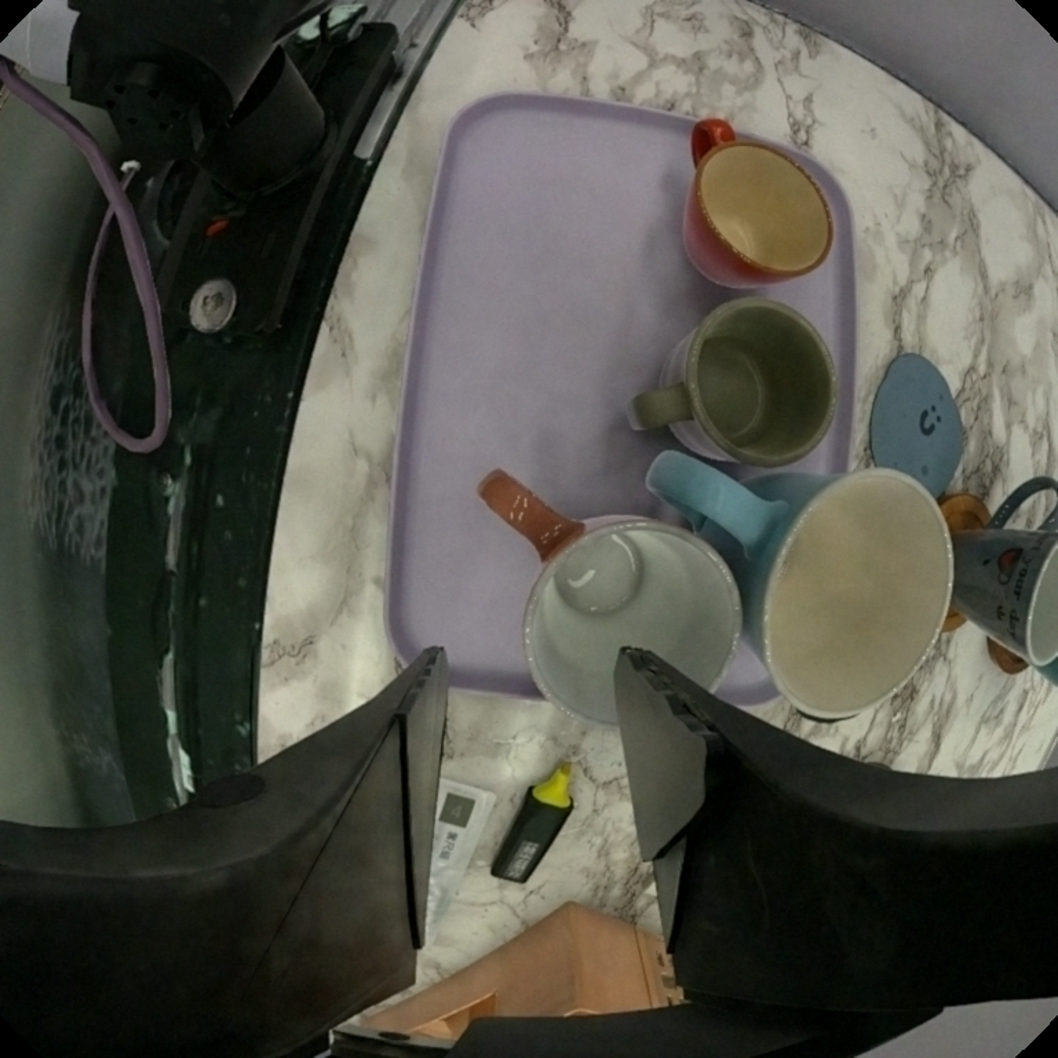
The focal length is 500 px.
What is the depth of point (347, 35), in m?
0.152
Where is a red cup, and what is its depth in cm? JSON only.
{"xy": [730, 210], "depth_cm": 19.6}
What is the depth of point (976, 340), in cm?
21.5
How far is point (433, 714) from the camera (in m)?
0.097
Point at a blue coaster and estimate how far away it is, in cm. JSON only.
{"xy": [900, 423], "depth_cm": 22.1}
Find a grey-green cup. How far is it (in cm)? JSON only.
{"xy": [759, 386], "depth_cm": 21.3}
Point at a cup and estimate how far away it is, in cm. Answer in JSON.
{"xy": [675, 605], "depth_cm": 18.8}
